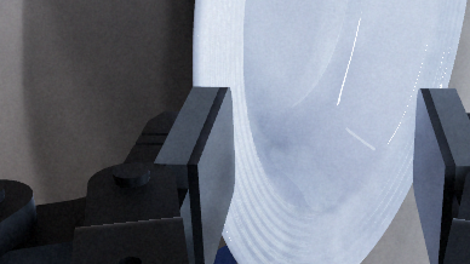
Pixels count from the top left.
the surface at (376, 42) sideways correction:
0.8 inches right
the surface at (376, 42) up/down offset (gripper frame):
1.8 inches down
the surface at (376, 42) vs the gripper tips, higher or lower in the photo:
higher
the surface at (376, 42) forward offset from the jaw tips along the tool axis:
8.4 inches
